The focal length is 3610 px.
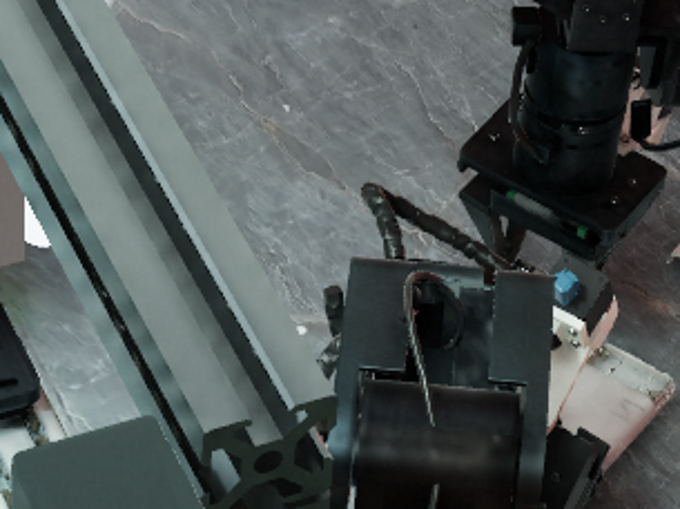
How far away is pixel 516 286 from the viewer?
5.135 feet

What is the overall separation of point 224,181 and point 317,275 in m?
0.095

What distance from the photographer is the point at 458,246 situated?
1.914 metres

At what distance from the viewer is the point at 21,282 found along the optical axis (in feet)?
6.936

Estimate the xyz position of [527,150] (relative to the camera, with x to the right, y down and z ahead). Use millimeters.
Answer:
(103, -57, 1984)

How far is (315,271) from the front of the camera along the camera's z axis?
2.134 m

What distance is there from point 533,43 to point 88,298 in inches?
46.46

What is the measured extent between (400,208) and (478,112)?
0.348 metres

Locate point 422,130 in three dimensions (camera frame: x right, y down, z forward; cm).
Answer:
(5.1, -7.6, 222.5)

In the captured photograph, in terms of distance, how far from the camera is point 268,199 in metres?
2.174

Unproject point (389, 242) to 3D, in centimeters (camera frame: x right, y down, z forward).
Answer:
(2.5, -0.6, 183.4)

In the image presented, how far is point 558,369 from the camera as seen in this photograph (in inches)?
76.10

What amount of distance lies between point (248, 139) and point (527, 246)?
0.187m

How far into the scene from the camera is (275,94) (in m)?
2.241

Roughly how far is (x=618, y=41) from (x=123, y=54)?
1.126 m

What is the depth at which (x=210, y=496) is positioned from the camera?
746 mm

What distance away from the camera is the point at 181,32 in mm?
2278

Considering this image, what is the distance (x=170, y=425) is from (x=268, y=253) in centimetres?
138.9
